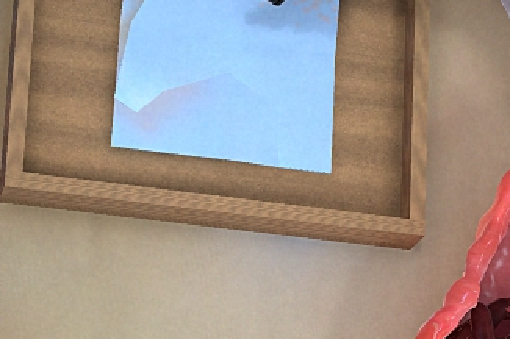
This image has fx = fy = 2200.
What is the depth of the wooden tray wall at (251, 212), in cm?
108.4
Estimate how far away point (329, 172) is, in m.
1.12
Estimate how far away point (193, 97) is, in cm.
110.4
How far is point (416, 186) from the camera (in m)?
1.11
